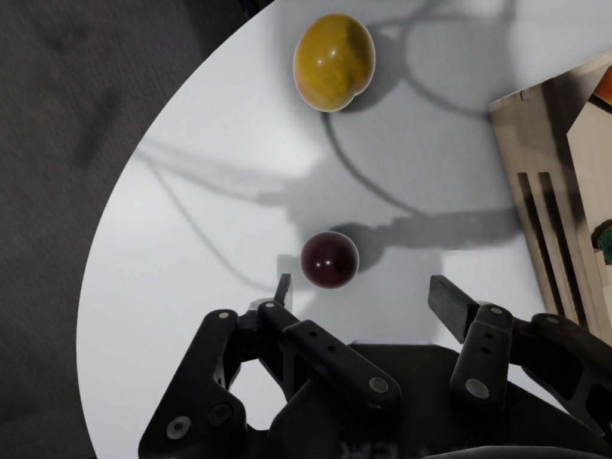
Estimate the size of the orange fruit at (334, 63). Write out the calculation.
Actual size ≈ 5.6 cm
Edge pixels: (303, 32), (362, 91)
Apparent size = √((362 - 303)² + (91 - 32)²) = 83 px
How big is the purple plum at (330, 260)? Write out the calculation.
Actual size ≈ 5.1 cm
Edge pixels: (299, 260), (359, 260)
Apparent size = 359 - 299 = 60 px
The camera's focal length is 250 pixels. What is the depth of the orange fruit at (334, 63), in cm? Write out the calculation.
Distance = focal length · actual size / apparent size = 250 · 5.6 / 83 = 16.9 cm
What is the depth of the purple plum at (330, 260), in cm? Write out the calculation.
Distance = focal length · actual size / apparent size = 250 · 5.1 / 60 = 21.2 cm
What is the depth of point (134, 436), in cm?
30.6
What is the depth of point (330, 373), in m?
0.071
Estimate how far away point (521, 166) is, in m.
0.206
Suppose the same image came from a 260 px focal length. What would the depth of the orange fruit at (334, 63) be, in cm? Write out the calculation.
Distance = focal length · actual size / apparent size = 260 · 5.6 / 83 = 17.5 cm
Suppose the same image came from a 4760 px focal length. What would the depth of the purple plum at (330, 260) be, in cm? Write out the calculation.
Distance = focal length · actual size / apparent size = 4760 · 5.1 / 60 = 404.6 cm
